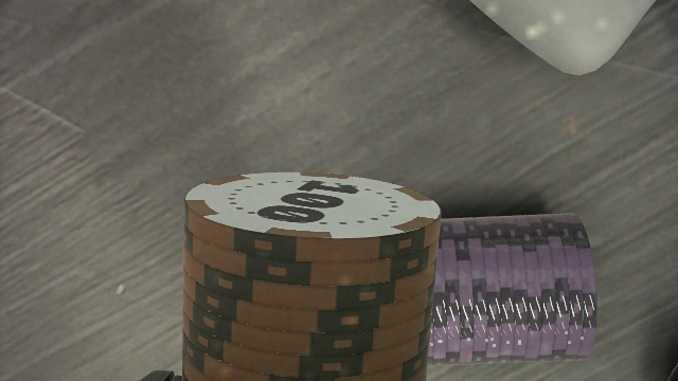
depth reading for the surface at (x=65, y=292): 10 inches.
the surface at (x=485, y=83) distance to camera: 9 inches.
viewer distance to the surface at (x=461, y=352): 8 inches.
